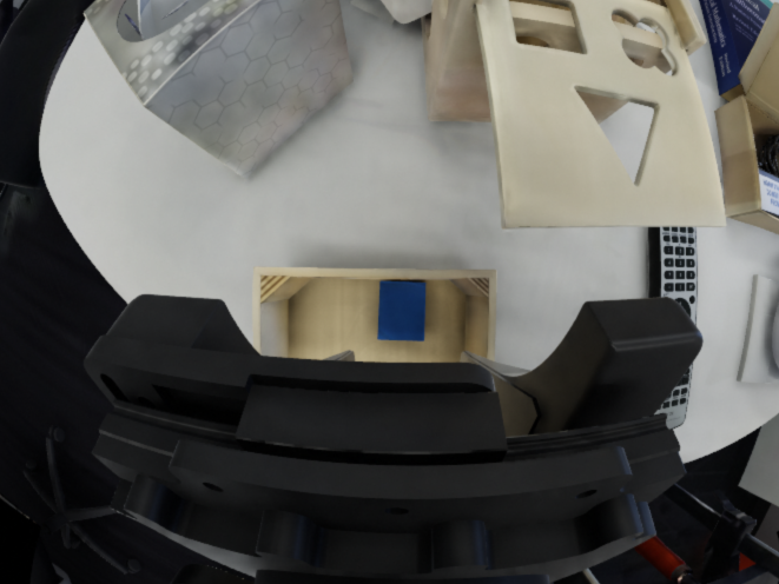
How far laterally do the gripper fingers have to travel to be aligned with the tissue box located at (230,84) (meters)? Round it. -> left: 0.09 m
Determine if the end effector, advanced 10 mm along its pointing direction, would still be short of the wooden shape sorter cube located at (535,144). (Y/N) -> Y
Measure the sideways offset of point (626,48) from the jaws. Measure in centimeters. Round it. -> right: 12 cm
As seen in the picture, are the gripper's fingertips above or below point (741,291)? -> below
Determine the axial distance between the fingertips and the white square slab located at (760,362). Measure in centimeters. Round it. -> 5 cm
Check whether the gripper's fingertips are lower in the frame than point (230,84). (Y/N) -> Y
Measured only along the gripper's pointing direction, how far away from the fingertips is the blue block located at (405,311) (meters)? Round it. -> 0.06 m
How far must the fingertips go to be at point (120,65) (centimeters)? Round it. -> 20 cm
